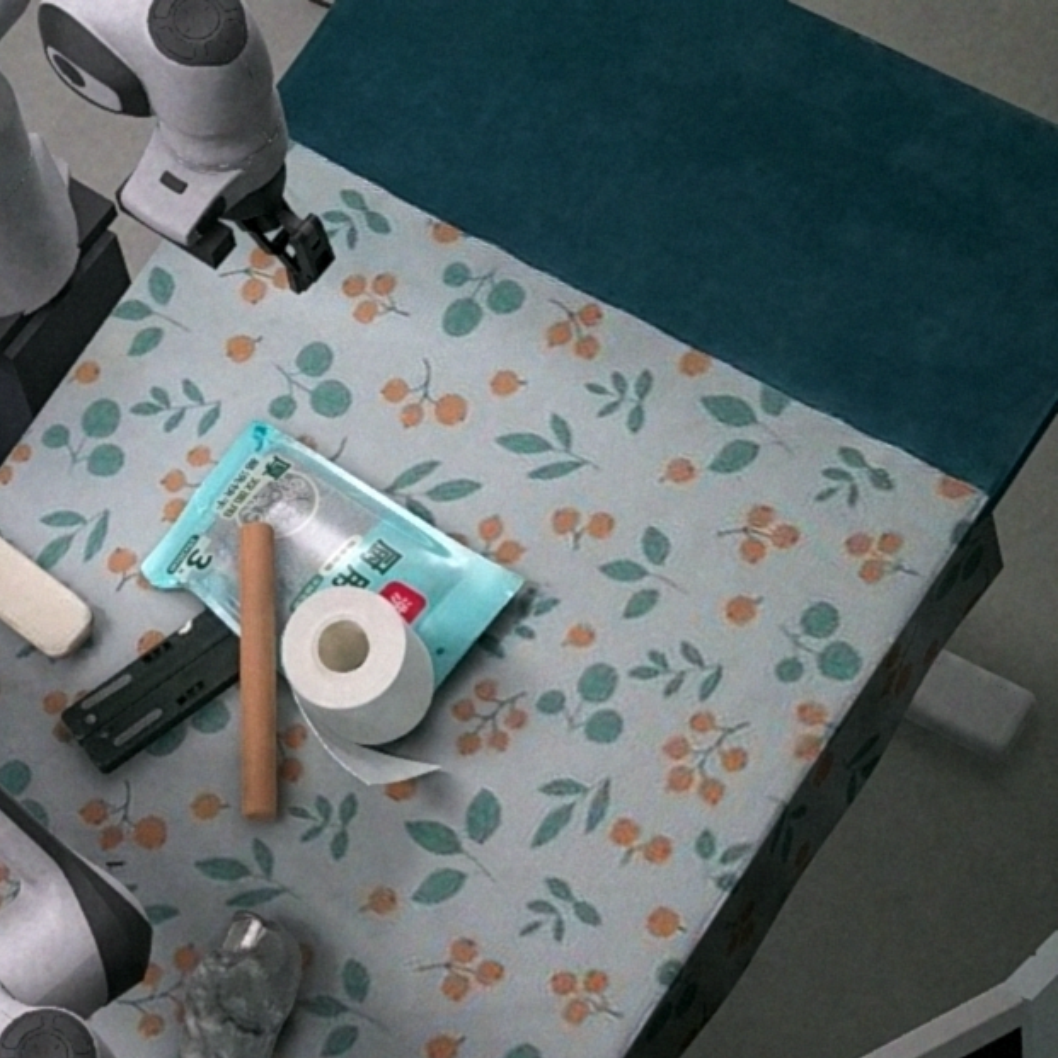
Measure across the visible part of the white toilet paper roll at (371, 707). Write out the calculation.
Actual size ≈ 15.6 cm
Edge pixels: (331, 586), (396, 781)
Size in the image = √((396 - 331)² + (781 - 586)²) = 206 px
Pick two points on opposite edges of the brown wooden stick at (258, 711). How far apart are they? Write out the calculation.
Actual size ≈ 24.3 cm
Edge pixels: (258, 521), (258, 820)
Size in the image = 820 - 521 = 299 px
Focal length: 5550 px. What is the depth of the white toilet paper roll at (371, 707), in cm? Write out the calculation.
Distance from the camera = focal length × actual size / size in the image = 5550 × 15.6 / 206 = 420.3 cm
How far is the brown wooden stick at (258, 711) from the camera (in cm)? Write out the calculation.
Distance from the camera = focal length × actual size / size in the image = 5550 × 24.3 / 299 = 451.1 cm
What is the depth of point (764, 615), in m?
4.30
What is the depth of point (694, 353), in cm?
441.6
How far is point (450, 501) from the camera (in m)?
4.39
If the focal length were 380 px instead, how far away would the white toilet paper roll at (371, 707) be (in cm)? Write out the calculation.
Distance from the camera = focal length × actual size / size in the image = 380 × 15.6 / 206 = 28.8 cm
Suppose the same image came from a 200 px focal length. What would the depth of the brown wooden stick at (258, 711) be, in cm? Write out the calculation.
Distance from the camera = focal length × actual size / size in the image = 200 × 24.3 / 299 = 16.3 cm
